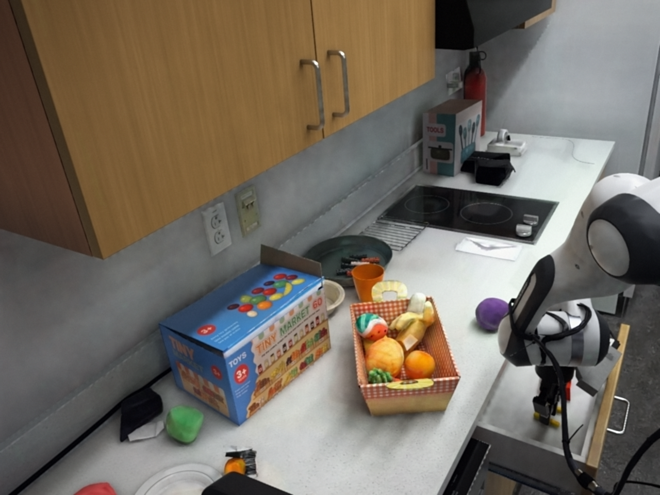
[request] distance from the green toy located at (179, 422) to pixel (574, 347) (cm)? Number only.
[reply] 70.7
[request] distance from the blue toy box located at (227, 334) to pixel (537, 334) (cm)? Number only.
[reply] 54.1
[request] distance from pixel (323, 100) to the large orange fruit located at (380, 354) (cm)? Number only.
[reply] 48.1
[request] distance from pixel (401, 221) to pixel (537, 88) (cm)? Number only.
[reply] 107.4
